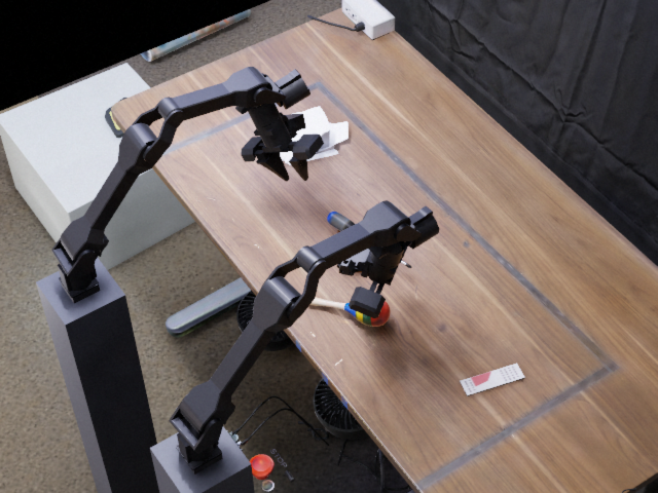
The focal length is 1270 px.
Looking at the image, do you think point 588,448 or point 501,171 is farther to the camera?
point 501,171

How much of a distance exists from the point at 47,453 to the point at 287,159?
113.5 cm

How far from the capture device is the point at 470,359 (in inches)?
99.48

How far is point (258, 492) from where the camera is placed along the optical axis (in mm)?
3328

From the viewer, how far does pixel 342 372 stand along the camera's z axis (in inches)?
98.88

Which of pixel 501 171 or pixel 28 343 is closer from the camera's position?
pixel 501 171

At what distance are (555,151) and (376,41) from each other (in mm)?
548

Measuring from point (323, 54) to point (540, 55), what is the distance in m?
0.55

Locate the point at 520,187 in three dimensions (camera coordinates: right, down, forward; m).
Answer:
(0.430, -0.133, 2.841)

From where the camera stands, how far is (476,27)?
3066mm

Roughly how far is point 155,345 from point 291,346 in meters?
0.39

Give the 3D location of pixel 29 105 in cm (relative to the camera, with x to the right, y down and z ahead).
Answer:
(-91.8, -43.3, 387.9)

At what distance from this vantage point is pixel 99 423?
289.1 centimetres

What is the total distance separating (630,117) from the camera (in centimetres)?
272.8

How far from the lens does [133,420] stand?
2962 mm

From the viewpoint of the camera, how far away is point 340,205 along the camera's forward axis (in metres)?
2.81

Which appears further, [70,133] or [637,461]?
[70,133]

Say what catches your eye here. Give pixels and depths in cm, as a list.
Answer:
- flat white rectangular strip [490, 382]: 248.4 cm
- white box [370, 13]: 318.5 cm
